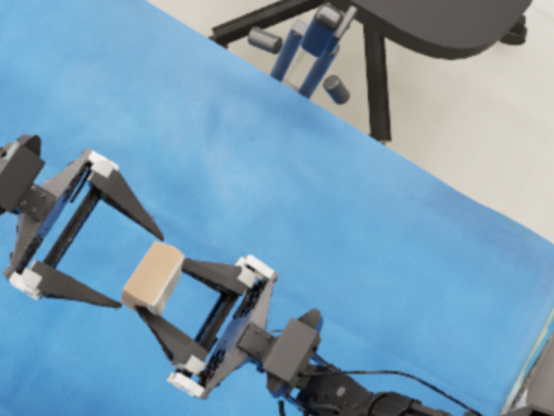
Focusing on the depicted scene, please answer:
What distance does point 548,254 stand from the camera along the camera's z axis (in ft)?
4.71

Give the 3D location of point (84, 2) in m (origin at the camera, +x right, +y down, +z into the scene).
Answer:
(-0.238, -0.255, 1.415)

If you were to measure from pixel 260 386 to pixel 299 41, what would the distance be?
40.8cm

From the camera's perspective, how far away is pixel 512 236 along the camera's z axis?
1437mm

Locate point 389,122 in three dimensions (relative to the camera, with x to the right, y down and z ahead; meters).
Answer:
(0.208, -0.158, 2.126)

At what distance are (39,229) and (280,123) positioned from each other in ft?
1.44

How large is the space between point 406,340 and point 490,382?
0.376 feet

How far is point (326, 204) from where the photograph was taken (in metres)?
1.41

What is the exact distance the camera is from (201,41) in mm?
1427

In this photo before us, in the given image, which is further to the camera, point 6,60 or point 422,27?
point 422,27

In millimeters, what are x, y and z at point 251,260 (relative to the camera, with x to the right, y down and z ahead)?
(-26, 53, 1149)

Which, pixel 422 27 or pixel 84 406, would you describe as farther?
pixel 422 27

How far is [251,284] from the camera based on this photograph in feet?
3.74

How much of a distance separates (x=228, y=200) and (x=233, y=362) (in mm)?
316

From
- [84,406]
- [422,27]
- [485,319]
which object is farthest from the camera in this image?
[422,27]

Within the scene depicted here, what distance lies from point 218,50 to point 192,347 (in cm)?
45.9

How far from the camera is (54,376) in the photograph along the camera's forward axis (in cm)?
132.2

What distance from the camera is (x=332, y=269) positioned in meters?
1.40

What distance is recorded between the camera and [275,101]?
142.6 centimetres

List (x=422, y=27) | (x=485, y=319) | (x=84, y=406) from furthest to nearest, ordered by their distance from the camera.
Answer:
(x=422, y=27)
(x=485, y=319)
(x=84, y=406)

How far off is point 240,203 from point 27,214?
384mm

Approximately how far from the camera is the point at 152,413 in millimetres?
1330
